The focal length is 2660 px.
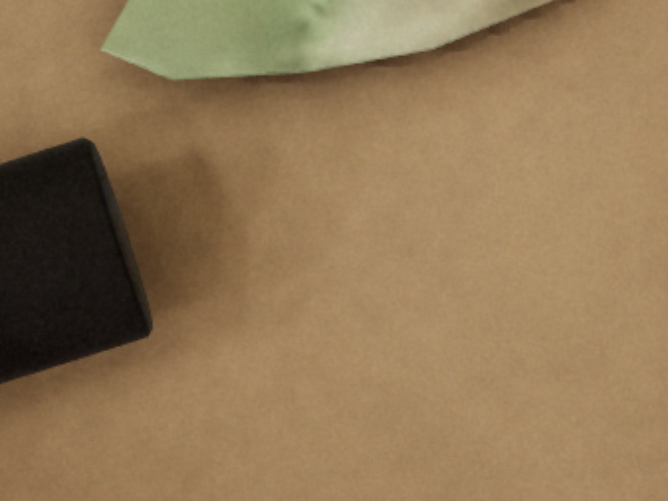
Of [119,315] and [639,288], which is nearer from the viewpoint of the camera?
[119,315]

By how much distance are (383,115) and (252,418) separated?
0.135 feet

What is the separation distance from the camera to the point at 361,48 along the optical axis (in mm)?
321

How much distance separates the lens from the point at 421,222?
325 millimetres

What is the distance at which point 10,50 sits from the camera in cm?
33.2

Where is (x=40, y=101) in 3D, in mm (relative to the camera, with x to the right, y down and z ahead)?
(-37, -19, 330)

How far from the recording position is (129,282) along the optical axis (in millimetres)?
285

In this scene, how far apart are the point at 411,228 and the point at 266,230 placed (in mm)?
18

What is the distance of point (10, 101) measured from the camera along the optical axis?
331mm

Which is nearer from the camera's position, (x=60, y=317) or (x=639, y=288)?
(x=60, y=317)

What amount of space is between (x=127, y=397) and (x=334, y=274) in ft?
0.096

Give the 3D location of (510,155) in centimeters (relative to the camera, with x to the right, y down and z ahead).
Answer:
(2.2, -1.2, 32.7)

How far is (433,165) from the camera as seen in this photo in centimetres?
32.7

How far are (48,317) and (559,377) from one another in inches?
2.67

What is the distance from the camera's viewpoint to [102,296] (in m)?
0.284

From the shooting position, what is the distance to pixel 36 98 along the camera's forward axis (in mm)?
331

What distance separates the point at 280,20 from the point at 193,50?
1.1 cm

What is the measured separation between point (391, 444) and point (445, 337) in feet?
0.048

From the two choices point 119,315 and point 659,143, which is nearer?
point 119,315

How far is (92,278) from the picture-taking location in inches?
11.16

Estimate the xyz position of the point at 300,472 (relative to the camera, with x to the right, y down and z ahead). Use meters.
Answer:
(-0.004, 0.026, 0.317)
